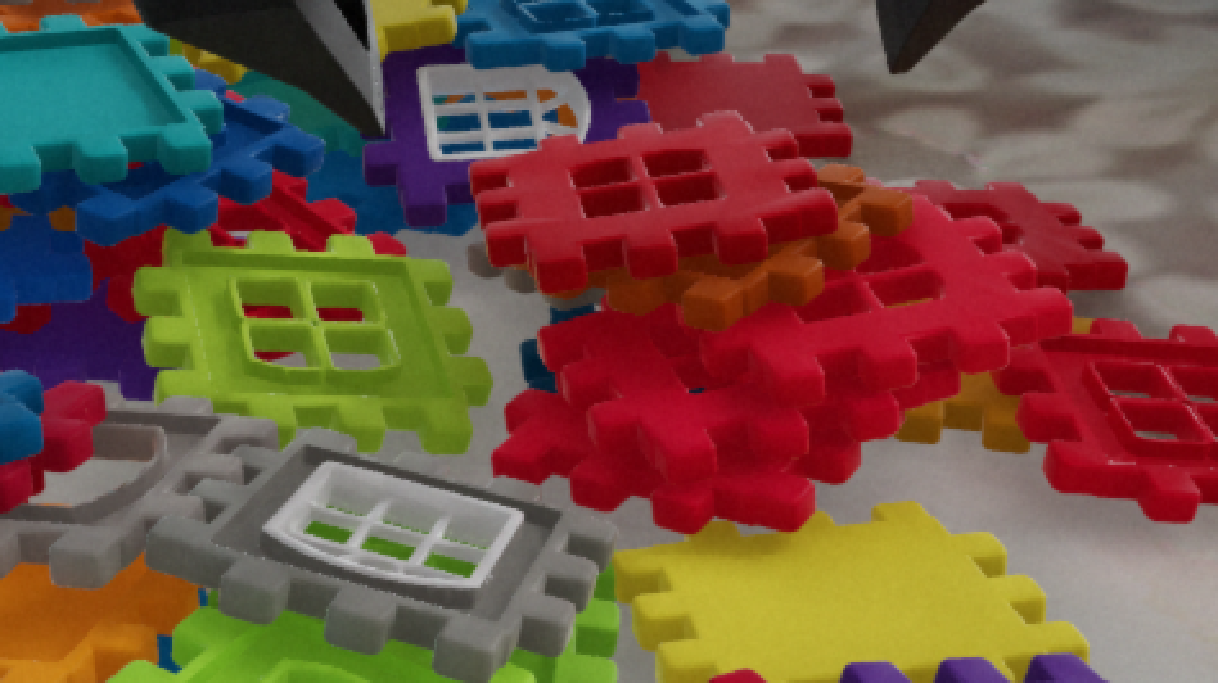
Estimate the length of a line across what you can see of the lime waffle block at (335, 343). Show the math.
Real size ≈ 5.6 cm
Opposite edges: (144, 335), (467, 349)
Size in the image = sqrt((467 - 144)^2 + (349 - 335)^2) = 323 px
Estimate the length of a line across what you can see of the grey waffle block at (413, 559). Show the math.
Real size ≈ 5.4 cm
Opposite edges: (200, 499), (585, 608)
Size in the image = sqrt((585 - 200)^2 + (608 - 499)^2) = 400 px
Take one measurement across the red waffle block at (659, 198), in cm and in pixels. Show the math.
Real size ≈ 5.6 cm
Opposite edges: (480, 225), (816, 175)
Size in the image = sqrt((816 - 480)^2 + (225 - 175)^2) = 340 px
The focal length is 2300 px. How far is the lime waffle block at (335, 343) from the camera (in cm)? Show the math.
Depth = focal length * real size / size in the image = 2300 * 5.6 / 323 = 39.9 cm
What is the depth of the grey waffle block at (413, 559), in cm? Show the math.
Depth = focal length * real size / size in the image = 2300 * 5.4 / 400 = 31.1 cm
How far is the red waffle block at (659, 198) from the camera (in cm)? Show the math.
Depth = focal length * real size / size in the image = 2300 * 5.6 / 340 = 37.9 cm
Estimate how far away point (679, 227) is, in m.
0.362
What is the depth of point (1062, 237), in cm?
42.6
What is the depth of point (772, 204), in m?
0.366
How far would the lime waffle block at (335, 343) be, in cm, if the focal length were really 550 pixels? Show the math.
Depth = focal length * real size / size in the image = 550 * 5.6 / 323 = 9.5 cm
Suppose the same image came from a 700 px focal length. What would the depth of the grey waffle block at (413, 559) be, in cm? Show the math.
Depth = focal length * real size / size in the image = 700 * 5.4 / 400 = 9.5 cm
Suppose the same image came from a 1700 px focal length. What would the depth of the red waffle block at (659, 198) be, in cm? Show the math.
Depth = focal length * real size / size in the image = 1700 * 5.6 / 340 = 28.0 cm
